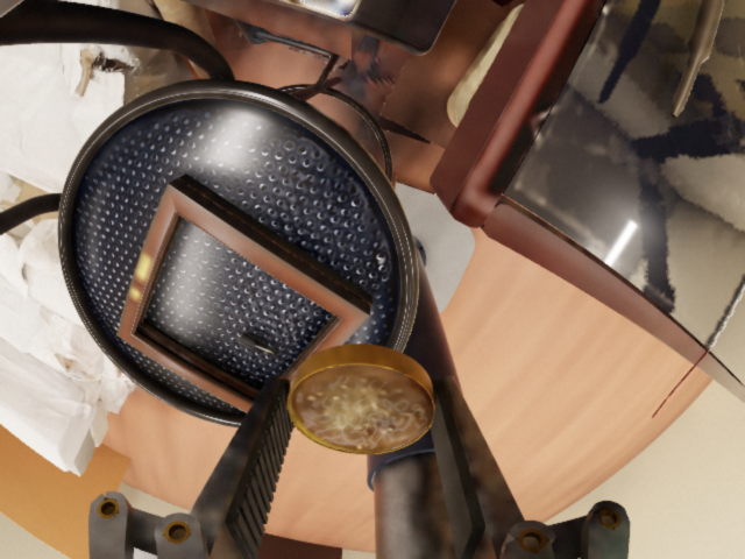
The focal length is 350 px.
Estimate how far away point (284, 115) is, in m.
0.219
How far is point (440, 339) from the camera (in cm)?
66.0
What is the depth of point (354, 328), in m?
0.268
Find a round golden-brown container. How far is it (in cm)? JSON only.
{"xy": [375, 419], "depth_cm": 12.0}
